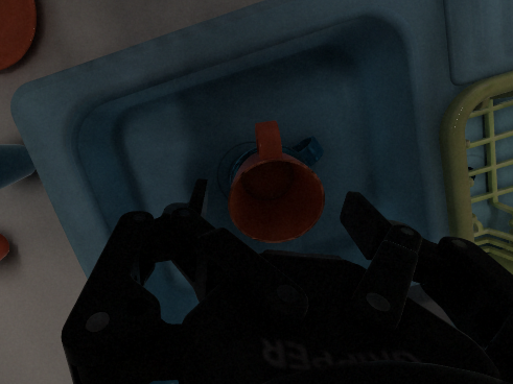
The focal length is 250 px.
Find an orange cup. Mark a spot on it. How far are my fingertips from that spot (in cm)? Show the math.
Where the fingertips would meet: pixel (272, 189), depth ≈ 17.0 cm
Orange cup: pixel (286, 192), depth ≈ 19.5 cm
Ahead = object depth - fingertip depth = 19.5 - 17.0 = 2.5 cm
Right of the fingertips ≈ 1.6 cm
Down from the fingertips ≈ 0.4 cm
Total distance = √(ahead² + right² + down²) = √(2.5² + 1.6² + 0.4²) = 3.0 cm
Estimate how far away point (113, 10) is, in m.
0.216
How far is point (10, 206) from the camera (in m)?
0.251
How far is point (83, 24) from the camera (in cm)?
21.8
